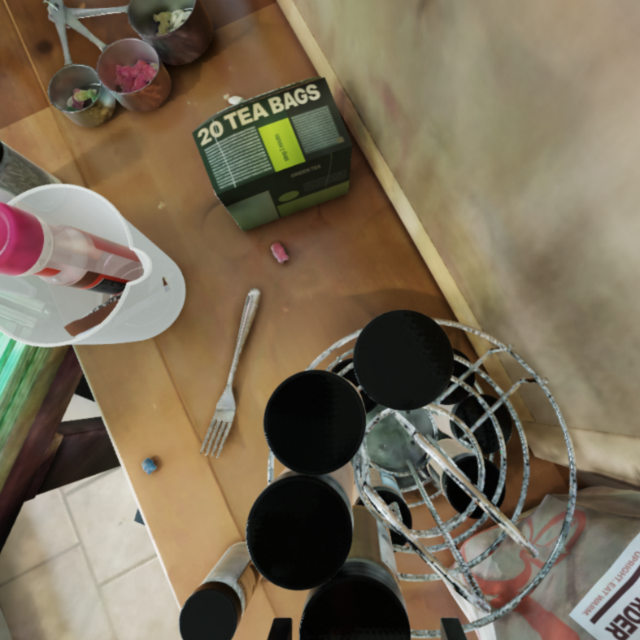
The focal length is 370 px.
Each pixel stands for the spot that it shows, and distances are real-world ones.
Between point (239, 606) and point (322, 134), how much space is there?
40.7 centimetres

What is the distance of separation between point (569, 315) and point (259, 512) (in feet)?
0.685

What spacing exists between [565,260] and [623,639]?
182mm

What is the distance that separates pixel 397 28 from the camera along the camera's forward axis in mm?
258

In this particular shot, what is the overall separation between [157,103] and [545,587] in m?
0.593

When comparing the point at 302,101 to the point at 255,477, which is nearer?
the point at 302,101

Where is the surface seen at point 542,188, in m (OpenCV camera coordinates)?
(0.124, -0.073, 0.195)

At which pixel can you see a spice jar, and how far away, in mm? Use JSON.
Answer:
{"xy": [406, 353], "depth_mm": 161}

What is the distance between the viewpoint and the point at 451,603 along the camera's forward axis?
346mm

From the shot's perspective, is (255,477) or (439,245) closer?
(439,245)

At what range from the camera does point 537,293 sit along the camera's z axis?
23.9cm

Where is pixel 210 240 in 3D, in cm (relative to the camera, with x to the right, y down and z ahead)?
(-12.1, -9.0, 43.6)

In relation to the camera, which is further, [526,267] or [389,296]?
[389,296]

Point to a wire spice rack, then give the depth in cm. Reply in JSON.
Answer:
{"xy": [406, 456], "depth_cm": 36.2}

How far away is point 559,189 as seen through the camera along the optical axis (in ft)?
0.603

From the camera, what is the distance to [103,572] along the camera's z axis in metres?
1.256

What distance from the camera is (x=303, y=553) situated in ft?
0.500

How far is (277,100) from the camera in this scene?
13.92 inches

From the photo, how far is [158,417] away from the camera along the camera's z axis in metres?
0.409

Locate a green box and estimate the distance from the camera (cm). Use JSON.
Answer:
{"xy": [276, 158], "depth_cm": 35.2}
